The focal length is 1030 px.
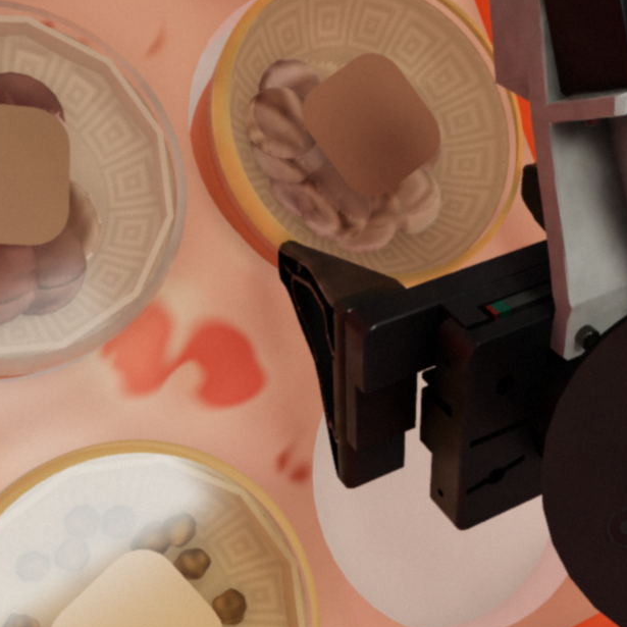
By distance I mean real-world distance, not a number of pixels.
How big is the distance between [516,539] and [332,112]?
0.592ft

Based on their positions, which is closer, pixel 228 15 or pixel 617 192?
pixel 617 192

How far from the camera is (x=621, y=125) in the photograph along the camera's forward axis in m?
0.238

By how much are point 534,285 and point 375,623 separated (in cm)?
15.0

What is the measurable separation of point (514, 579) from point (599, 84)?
23.1cm

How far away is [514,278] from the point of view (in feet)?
0.843

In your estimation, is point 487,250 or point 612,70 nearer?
point 612,70

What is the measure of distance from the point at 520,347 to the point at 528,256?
0.030 meters

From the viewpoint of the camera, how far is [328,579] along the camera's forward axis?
0.345m

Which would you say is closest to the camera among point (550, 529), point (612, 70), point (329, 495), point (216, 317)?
point (550, 529)

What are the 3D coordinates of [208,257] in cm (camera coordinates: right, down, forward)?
(-3.6, -1.9, 34.8)

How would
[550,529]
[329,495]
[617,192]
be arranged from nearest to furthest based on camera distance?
[550,529], [617,192], [329,495]

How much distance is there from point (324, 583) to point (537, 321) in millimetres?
143

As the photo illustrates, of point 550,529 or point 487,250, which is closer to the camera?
point 550,529

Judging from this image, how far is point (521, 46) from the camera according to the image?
0.239 meters

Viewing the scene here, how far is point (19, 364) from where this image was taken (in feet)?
0.961

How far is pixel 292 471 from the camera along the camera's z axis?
34.6 centimetres

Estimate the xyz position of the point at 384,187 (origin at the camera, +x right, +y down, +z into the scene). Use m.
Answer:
(0.024, -0.042, 0.341)

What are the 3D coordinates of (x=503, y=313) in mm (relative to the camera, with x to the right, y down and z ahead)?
(46, 0, 248)

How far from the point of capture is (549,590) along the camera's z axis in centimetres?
37.6

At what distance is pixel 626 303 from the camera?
0.248m

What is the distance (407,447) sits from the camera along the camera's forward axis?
1.273ft

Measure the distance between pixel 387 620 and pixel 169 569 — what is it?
0.297ft
